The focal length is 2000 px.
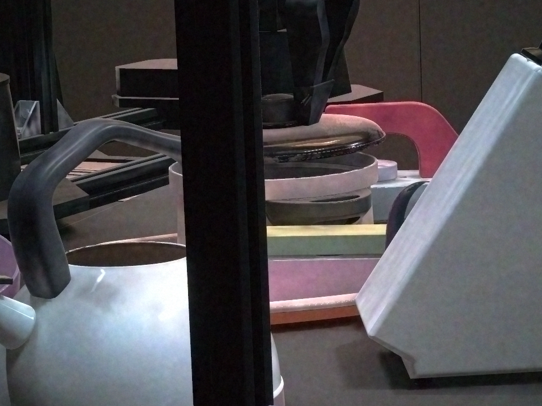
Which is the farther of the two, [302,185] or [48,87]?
[48,87]

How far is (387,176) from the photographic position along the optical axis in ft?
4.049

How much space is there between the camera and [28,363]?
2.527 ft

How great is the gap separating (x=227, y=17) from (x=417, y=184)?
1.100ft

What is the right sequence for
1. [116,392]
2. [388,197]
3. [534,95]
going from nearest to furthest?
[116,392], [534,95], [388,197]

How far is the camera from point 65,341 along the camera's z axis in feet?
2.508

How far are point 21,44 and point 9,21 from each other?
0.144ft

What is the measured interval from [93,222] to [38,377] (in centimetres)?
51.7

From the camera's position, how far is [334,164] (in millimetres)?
1128

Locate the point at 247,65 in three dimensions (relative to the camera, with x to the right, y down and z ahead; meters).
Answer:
(-0.008, -0.044, 0.634)

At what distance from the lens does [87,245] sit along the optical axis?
3.950 feet

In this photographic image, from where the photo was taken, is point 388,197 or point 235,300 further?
point 388,197

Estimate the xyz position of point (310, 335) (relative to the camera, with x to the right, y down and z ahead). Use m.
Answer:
(0.019, 0.063, 0.952)

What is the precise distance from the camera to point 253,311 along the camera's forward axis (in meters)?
0.650

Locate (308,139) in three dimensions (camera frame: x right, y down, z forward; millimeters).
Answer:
(20, -33, 1041)

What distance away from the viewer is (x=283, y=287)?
1.001 metres

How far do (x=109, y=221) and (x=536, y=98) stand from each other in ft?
1.658

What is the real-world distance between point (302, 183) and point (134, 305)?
27.9 centimetres

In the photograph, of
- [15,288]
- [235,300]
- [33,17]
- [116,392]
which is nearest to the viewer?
[235,300]

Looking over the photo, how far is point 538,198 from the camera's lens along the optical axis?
0.835 metres

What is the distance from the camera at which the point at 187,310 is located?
30.39 inches

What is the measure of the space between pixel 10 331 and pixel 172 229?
0.480 meters

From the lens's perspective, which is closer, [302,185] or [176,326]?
[176,326]
